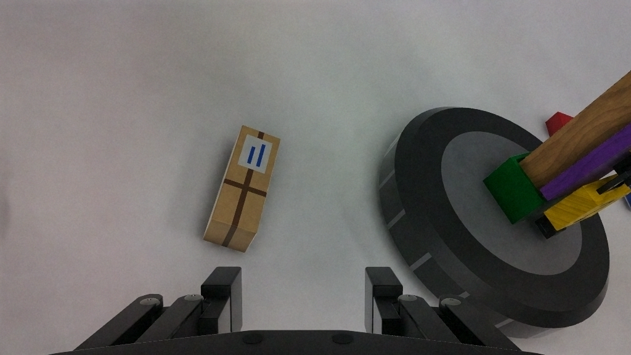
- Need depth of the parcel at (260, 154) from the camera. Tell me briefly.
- Looking through the camera, the parcel at (260, 154) is about 258 millimetres away.
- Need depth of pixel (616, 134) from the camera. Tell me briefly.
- Looking through the camera, pixel (616, 134) is about 222 millimetres away.
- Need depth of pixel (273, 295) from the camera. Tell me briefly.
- Looking through the camera, pixel (273, 295) is about 241 millimetres away.
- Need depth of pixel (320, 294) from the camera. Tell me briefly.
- Looking through the camera, pixel (320, 294) is about 251 millimetres away.
